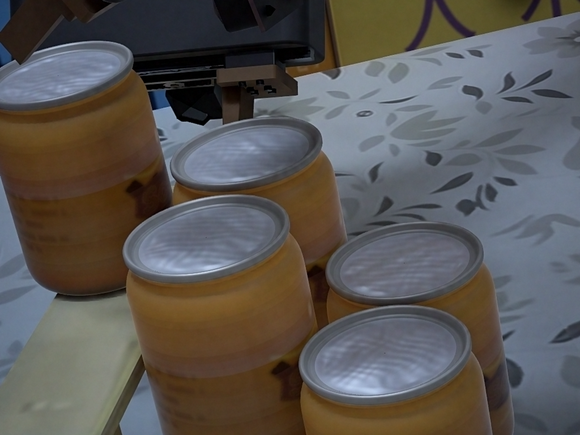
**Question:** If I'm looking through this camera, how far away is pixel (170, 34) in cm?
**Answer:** I'd estimate 76.1 cm.

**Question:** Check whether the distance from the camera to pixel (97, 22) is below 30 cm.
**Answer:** No

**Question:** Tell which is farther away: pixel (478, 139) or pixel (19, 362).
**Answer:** Farther: pixel (478, 139)

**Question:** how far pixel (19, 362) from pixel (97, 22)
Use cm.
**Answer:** 17.9 cm

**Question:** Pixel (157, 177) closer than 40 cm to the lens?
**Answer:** No

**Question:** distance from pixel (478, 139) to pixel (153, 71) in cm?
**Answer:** Roughly 34.5 cm in a straight line.

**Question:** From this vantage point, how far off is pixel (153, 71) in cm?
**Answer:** I'd estimate 77.1 cm.

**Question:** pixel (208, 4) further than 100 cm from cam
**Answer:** No

